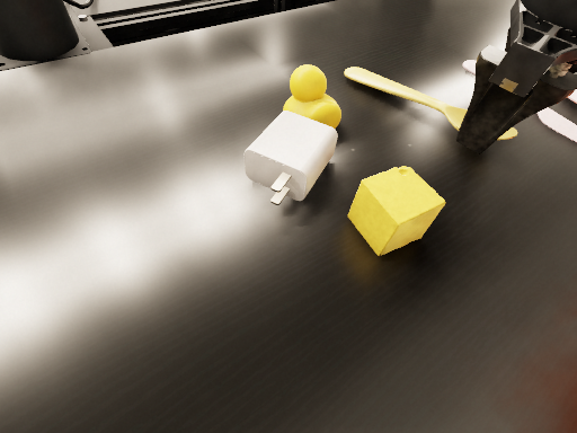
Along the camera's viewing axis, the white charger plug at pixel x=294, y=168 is 19 cm out.
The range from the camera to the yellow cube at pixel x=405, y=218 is 16 cm.
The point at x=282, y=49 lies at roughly 34 cm from the camera.
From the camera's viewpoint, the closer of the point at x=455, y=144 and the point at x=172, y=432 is the point at x=172, y=432.
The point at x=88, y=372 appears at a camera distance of 14 cm.
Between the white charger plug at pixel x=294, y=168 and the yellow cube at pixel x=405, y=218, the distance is 7 cm.
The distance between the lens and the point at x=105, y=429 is 13 cm.
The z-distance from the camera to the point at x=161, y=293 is 17 cm.
